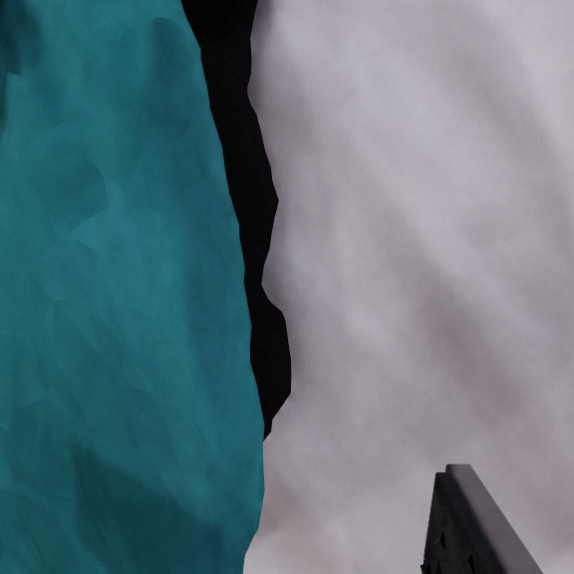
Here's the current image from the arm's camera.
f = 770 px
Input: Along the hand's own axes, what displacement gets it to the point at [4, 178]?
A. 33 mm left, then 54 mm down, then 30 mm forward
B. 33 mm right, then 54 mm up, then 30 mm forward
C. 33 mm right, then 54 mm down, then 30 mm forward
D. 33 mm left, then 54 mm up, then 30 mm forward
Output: D. 33 mm left, then 54 mm up, then 30 mm forward
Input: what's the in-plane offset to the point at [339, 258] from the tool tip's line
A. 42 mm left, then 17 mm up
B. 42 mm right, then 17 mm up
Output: B. 42 mm right, then 17 mm up
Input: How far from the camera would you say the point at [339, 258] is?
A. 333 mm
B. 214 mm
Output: B. 214 mm
